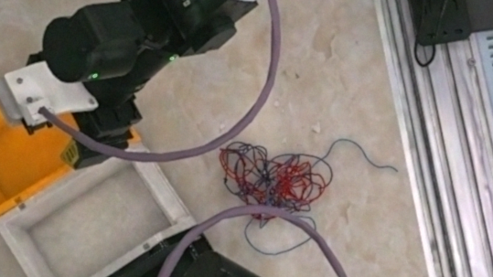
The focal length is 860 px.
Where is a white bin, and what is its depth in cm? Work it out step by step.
Location: (82, 244)
Opposite edges: (21, 266), (165, 178)
Size in the image = √((165 - 21)² + (266 - 178)²) = 169 px
Actual size ≈ 18.4 cm
Depth = focal length · actual size / size in the image = 860 · 18.4 / 169 = 93.6 cm
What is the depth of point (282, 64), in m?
1.071
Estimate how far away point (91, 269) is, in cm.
100.5
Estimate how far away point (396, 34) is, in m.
1.108
